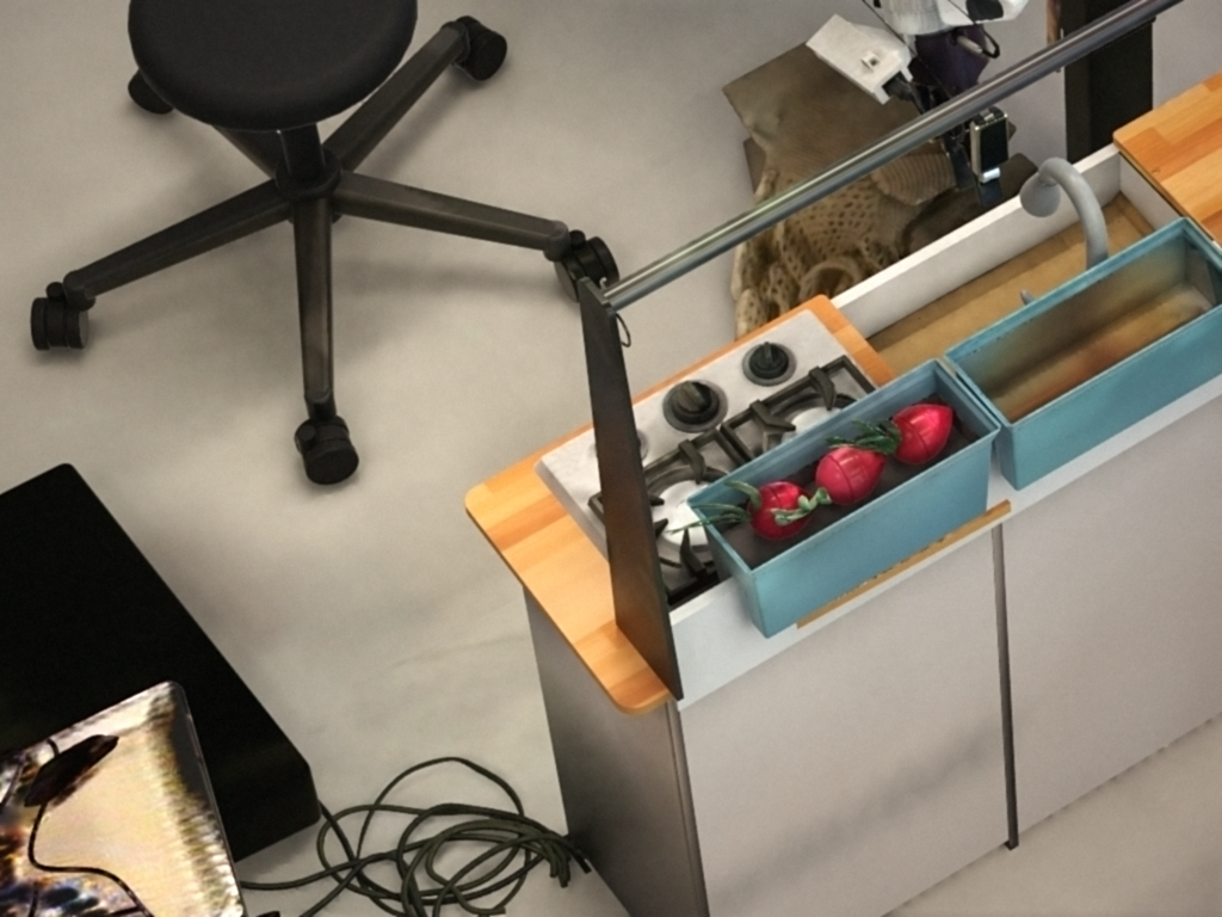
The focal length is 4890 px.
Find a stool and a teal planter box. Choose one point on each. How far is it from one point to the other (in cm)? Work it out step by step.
Stool: at (334, 47), depth ≈ 494.9 cm
Teal planter box: at (1080, 394), depth ≈ 421.3 cm
Difference across the image ≈ 77.4 cm
Depth difference = 494.9 − 421.3 = 73.6 cm
Distance = √(difference across the image² + depth difference²) = √(77.4² + 73.6²) = 106.8 cm
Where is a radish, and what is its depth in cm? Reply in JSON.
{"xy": [764, 500], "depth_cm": 415.4}
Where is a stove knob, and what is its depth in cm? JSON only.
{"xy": [703, 399], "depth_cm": 438.2}
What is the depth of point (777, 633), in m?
4.21
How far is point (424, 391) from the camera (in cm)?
519.5
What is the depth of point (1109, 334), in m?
4.30
